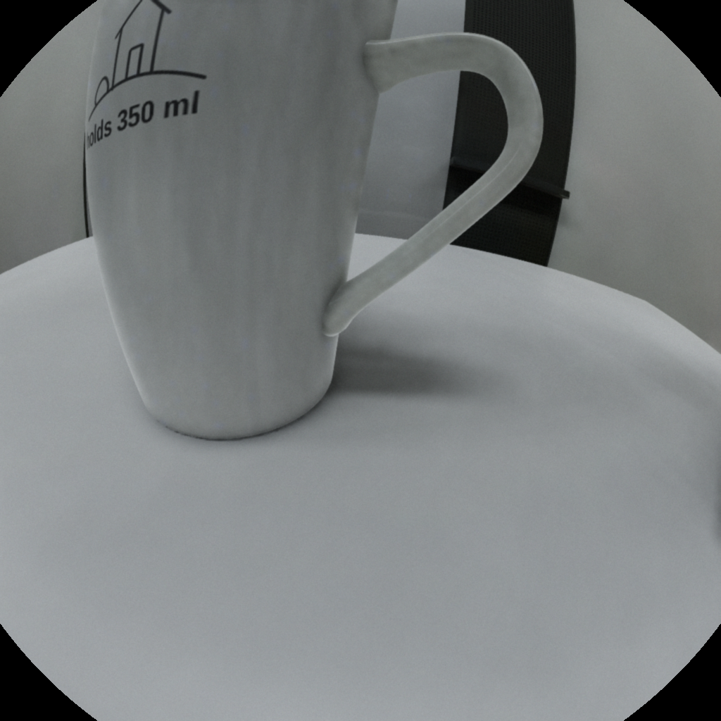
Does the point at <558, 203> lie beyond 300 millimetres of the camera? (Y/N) Y.
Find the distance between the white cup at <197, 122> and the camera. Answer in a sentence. The range from the camera to the white cup at <197, 122> is 34 millimetres.
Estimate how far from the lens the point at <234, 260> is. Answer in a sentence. The distance between the camera and the point at <234, 260> comes out to 51 millimetres.
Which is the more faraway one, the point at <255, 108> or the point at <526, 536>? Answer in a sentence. As for the point at <255, 108> and the point at <526, 536>, the farther away is the point at <526, 536>.
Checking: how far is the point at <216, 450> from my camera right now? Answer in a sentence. The estimated depth of the point at <216, 450> from the camera is 72 millimetres.
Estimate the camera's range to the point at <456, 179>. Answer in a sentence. The scene depth at the point at <456, 179> is 622 millimetres.
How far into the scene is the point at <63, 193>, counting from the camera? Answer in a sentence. The distance from the camera to the point at <63, 193> is 639 millimetres.
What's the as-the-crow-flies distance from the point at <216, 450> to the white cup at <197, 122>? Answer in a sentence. The vector from the point at <216, 450> to the white cup at <197, 122> has a length of 73 millimetres.
